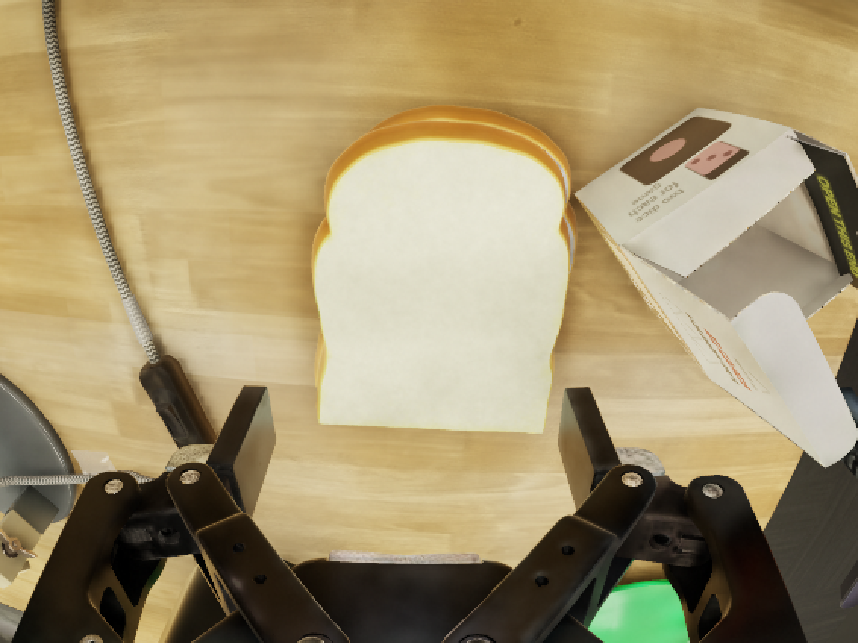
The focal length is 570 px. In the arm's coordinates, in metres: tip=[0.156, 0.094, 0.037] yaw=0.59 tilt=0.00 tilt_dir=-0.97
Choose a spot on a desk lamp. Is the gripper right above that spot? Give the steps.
Desk lamp: at (20, 536)
Going straight down, the gripper lands at: (420, 309)
Offset right in the picture ~ -0.270 m
Offset up in the picture ~ -0.174 m
Picture right, in the arm's axes = (cos(yaw), sin(yaw)) = (cos(0.59), sin(0.59)) = (0.831, 0.556)
Picture up, in the arm's axes = (-sin(yaw), cos(yaw)) = (-0.556, 0.831)
Move = offset right * picture right + offset up * picture up = -0.270 * (0.831, 0.556) + (-0.174) * (-0.556, 0.831) = (-0.128, -0.295) m
New position = tip + move = (0.156, 0.094) + (-0.128, -0.295) = (0.028, -0.201) m
Distance to move = sqrt((-0.128)**2 + (-0.295)**2) = 0.322 m
Lined up (within 0.02 m)? 0.322 >= 0.02, so no
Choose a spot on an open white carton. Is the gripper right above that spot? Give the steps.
Open white carton: at (782, 214)
Going straight down, the gripper lands at: (420, 309)
Offset right in the picture ~ 0.158 m
Offset up in the picture ~ 0.041 m
Picture right, in the arm's axes = (cos(yaw), sin(yaw)) = (cos(0.59), sin(0.59)) = (0.831, 0.556)
Picture up, in the arm's axes = (-sin(yaw), cos(yaw)) = (-0.556, 0.831)
Move = offset right * picture right + offset up * picture up = 0.158 * (0.831, 0.556) + 0.041 * (-0.556, 0.831) = (0.109, 0.122) m
New position = tip + move = (0.156, 0.094) + (0.109, 0.122) = (0.265, 0.216) m
Distance to move = sqrt(0.109**2 + 0.122**2) = 0.164 m
Lined up (within 0.02 m)? 0.164 >= 0.02, so no
